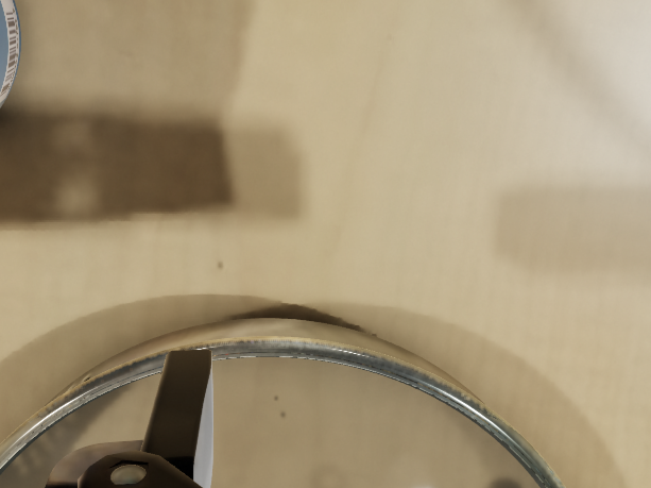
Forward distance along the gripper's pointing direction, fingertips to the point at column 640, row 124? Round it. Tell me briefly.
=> About 11cm along the axis.
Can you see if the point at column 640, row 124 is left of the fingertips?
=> No
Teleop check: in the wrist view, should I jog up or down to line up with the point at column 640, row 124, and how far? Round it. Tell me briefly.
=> About 3cm up.
